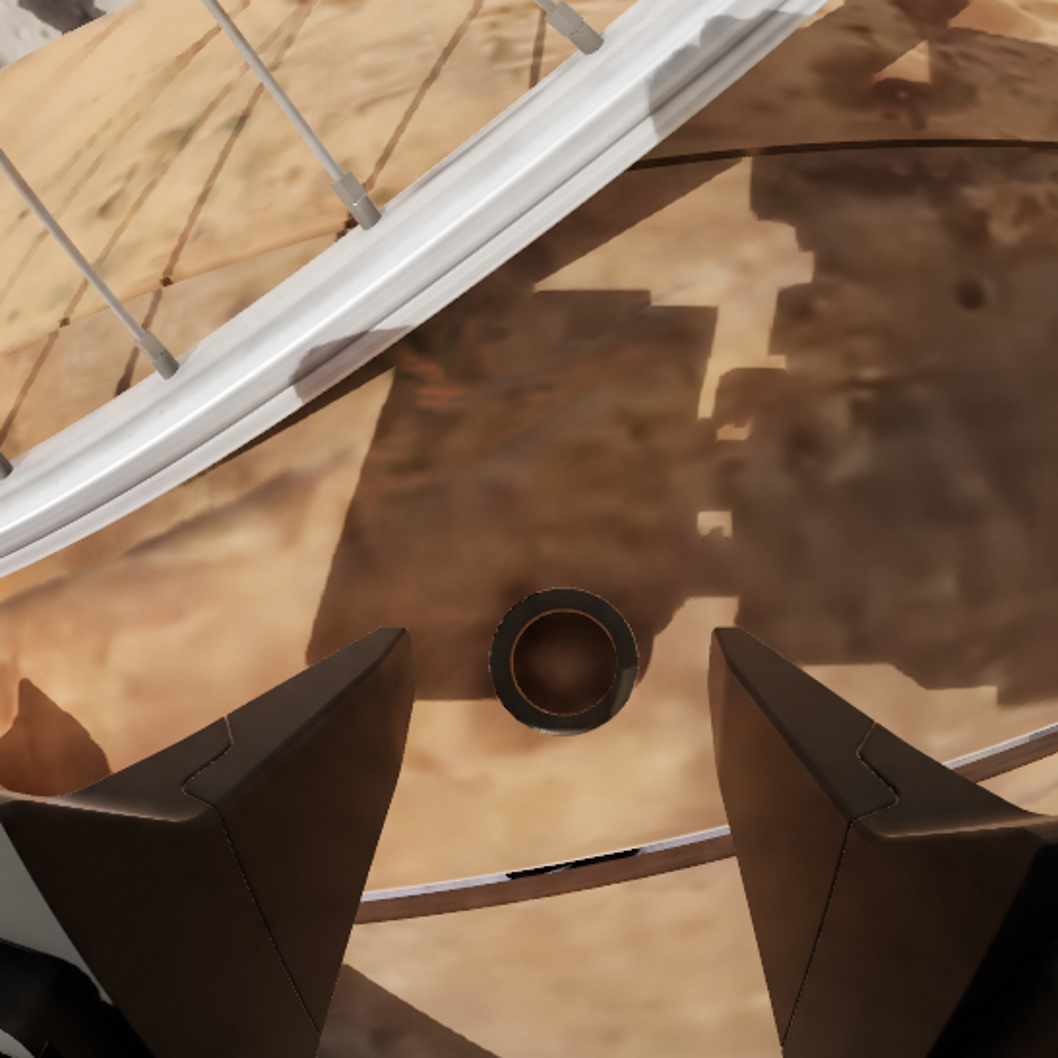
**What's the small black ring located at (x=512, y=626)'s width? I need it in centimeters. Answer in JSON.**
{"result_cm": 2.6}

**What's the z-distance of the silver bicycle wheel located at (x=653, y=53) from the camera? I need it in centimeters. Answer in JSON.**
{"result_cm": 9.7}

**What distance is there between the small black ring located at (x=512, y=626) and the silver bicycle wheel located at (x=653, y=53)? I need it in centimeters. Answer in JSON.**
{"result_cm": 9.8}

